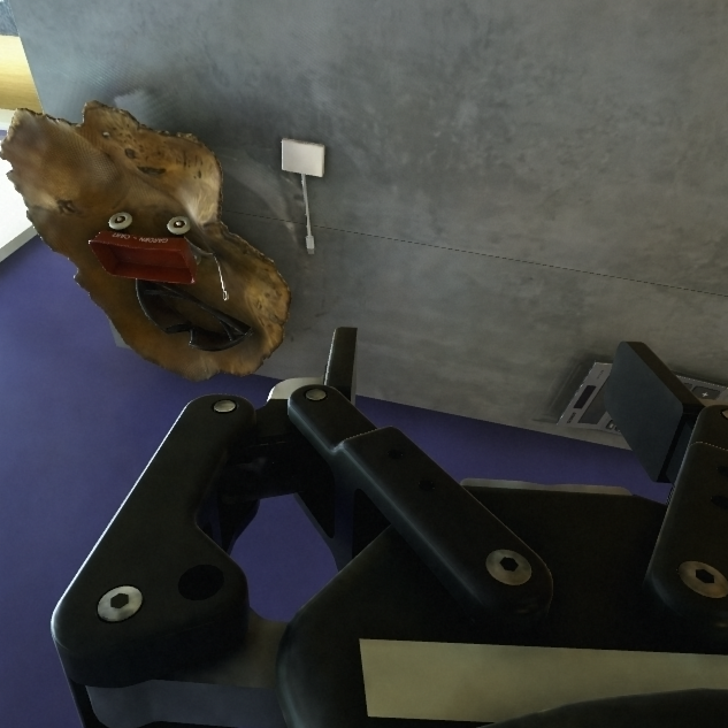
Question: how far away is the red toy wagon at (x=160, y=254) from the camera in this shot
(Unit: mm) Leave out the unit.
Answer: 552

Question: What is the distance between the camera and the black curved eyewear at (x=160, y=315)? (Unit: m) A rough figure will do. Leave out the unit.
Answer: 0.61

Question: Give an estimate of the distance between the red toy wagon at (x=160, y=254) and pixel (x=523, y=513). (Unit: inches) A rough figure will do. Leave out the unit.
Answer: 21

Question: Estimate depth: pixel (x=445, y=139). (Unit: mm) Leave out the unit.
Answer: 459

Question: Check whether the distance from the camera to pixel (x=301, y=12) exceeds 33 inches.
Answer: no

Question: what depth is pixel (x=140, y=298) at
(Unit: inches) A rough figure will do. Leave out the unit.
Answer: 23

